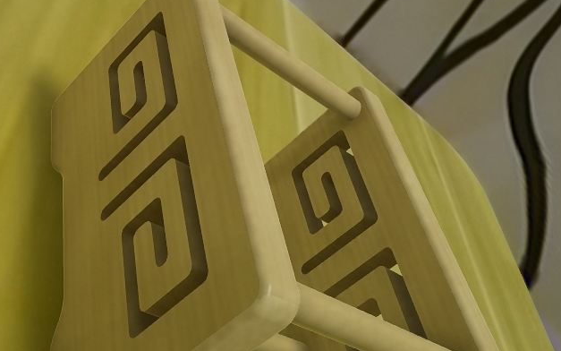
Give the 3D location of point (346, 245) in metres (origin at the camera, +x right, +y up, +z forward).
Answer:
(0.018, -0.019, 0.203)

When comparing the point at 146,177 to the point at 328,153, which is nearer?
the point at 146,177

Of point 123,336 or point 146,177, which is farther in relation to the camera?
point 146,177

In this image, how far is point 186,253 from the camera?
13.2 centimetres

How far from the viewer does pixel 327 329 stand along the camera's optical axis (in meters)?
0.132

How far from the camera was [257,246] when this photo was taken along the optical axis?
0.120m

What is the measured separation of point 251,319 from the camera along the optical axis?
0.116m

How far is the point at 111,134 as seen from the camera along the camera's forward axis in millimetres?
172

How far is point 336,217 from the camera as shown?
21.0 cm

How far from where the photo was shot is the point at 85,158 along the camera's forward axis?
0.581 feet

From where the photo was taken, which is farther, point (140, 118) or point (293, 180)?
point (293, 180)

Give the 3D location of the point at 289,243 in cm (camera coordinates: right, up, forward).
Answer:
(0.3, -2.0, 22.0)

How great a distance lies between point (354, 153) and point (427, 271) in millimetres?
47

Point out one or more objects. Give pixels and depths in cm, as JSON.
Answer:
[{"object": "light wooden coaster holder", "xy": [187, 267], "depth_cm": 13.1}]

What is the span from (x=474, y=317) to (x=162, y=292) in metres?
0.076

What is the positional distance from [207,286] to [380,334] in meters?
0.037

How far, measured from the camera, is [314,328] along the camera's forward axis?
0.431ft

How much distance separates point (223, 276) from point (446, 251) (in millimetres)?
80
